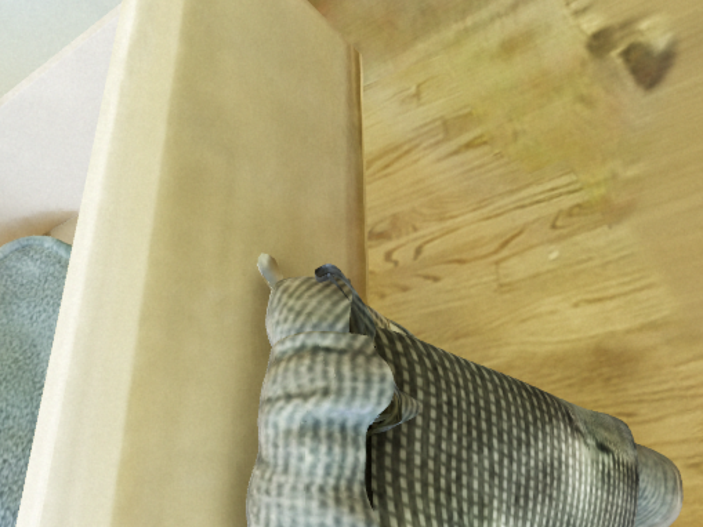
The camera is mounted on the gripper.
Query: The spot at pixel <213, 255> closer than 44cm to the lens?
Result: yep
Query: Could you estimate how much farther the spot at pixel <651, 261> is from the camera than the spot at pixel <319, 421>? Tell me briefly.
Result: My estimate is 79.5cm.
Query: what is the distance from camera to the spot at pixel <376, 222> minus the distance to the gray towel @ <390, 446>
Tell me briefly.
Result: Looks like 112.4cm.
Query: If you stretched a string from the spot at pixel <8, 331> straight to the gray towel @ <390, 446>, how long would it be? Tell me briefly.
Result: It comes to 30.4cm.
Query: Determine whether the spot at pixel <348, 386> is positioned at a distance of less than 40cm from the camera.
Result: yep
Query: How far into the scene is the spot at pixel <475, 77>, counting from the camera? Tell me briefly.
Result: Estimated at 134.1cm.
Query: Find the distance between the spot at pixel <319, 421> and the spot at pixel <475, 77>. Tell me briefly.
Result: It's about 123.3cm.
